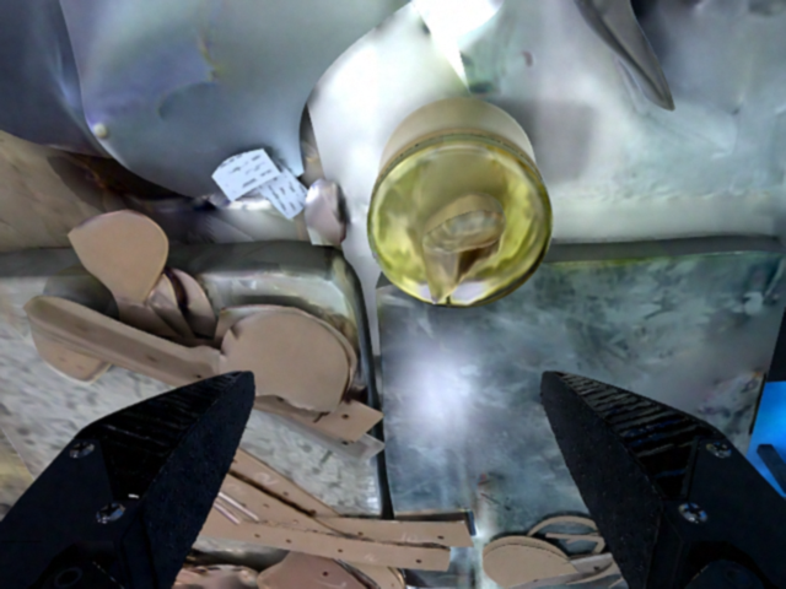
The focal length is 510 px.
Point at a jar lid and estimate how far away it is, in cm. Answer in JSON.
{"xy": [480, 194], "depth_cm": 21.0}
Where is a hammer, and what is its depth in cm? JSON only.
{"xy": [604, 16], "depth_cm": 22.6}
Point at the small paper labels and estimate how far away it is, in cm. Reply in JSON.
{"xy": [285, 185], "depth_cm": 31.5}
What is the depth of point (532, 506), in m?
0.403
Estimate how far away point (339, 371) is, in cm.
32.0
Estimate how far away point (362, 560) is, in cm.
44.6
